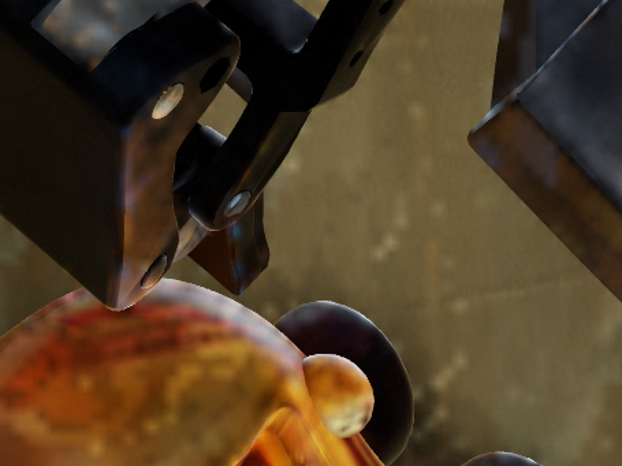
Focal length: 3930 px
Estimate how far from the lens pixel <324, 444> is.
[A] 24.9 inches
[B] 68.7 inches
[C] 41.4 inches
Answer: [A] 24.9 inches
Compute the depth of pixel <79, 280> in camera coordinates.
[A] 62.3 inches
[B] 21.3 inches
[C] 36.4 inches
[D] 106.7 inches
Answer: [B] 21.3 inches
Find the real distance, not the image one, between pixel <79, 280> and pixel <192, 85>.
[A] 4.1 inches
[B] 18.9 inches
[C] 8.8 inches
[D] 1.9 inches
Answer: [D] 1.9 inches
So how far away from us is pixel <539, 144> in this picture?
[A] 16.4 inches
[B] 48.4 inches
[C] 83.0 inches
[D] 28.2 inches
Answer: [A] 16.4 inches
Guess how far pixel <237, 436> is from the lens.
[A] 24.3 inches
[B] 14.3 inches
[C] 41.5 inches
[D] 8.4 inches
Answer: [A] 24.3 inches
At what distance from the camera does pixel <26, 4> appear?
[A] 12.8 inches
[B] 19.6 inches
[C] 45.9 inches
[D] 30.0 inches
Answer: [B] 19.6 inches
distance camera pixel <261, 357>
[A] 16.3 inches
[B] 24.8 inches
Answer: [B] 24.8 inches
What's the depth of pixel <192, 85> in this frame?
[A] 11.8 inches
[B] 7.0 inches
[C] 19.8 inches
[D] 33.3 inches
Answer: [C] 19.8 inches
